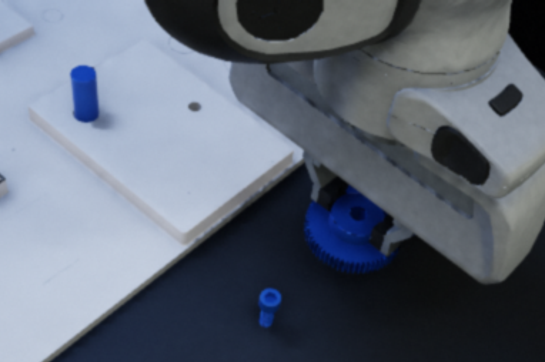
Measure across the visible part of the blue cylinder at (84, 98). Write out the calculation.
Real size ≈ 4.0 cm
Endpoints: (82, 65), (87, 122)
Size in pixels = √((87 - 82)² + (122 - 65)²) = 57 px
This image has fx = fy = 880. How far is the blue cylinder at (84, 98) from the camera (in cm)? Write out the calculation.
Depth = focal length × real size / size in pixels = 880 × 4.0 / 57 = 61.8 cm
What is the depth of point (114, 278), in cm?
53.8
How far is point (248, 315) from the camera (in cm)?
54.6
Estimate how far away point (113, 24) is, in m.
0.676
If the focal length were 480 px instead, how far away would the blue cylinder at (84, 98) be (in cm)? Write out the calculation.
Depth = focal length × real size / size in pixels = 480 × 4.0 / 57 = 33.7 cm
